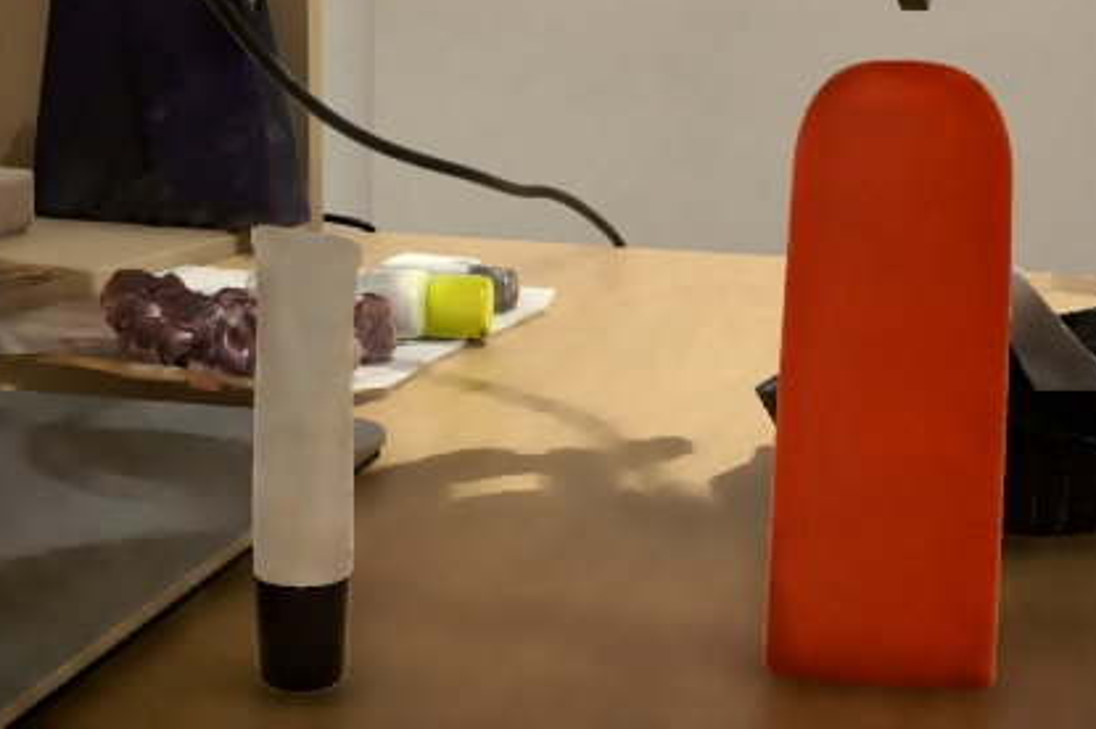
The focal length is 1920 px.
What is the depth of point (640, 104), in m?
1.730
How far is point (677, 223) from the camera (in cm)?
173.4
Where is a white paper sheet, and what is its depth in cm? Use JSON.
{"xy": [30, 334], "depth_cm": 68.0}
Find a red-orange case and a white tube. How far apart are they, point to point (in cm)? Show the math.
Red-orange case: at (933, 397), depth ≈ 35.1 cm
White tube: at (289, 423), depth ≈ 33.8 cm
Offset in the image plane ≈ 11.6 cm
Depth offset = 35.1 - 33.8 = 1.3 cm
Distance = √(offset in the image plane² + depth offset²) = √(11.6² + 1.3²) = 11.7 cm
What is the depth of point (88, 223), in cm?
94.9
